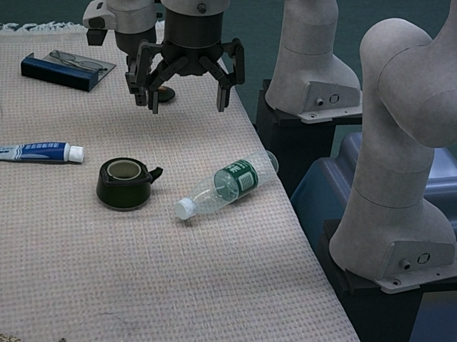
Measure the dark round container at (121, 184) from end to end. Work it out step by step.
Actual span ≈ 9.8 cm
Edges: (98, 175), (151, 192)
Span in pixels = √((151 - 98)² + (192 - 175)²) = 56 px
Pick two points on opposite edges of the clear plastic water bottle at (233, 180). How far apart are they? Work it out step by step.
Actual span ≈ 6.1 cm
Edges: (225, 166), (242, 196)
Span in pixels = √((242 - 225)² + (196 - 166)²) = 34 px
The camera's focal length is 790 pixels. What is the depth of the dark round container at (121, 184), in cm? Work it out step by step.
Distance = focal length · actual span / span in pixels = 790 · 9.8 / 56 = 138.3 cm
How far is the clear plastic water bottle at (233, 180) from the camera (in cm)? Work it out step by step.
Distance = focal length · actual span / span in pixels = 790 · 6.1 / 34 = 141.7 cm
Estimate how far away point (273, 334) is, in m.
1.173
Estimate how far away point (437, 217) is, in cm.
127.3
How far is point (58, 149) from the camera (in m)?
1.479
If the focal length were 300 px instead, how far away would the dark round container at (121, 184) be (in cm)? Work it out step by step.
Distance = focal length · actual span / span in pixels = 300 · 9.8 / 56 = 52.5 cm
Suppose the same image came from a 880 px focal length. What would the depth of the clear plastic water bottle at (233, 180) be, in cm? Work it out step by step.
Distance = focal length · actual span / span in pixels = 880 · 6.1 / 34 = 157.9 cm
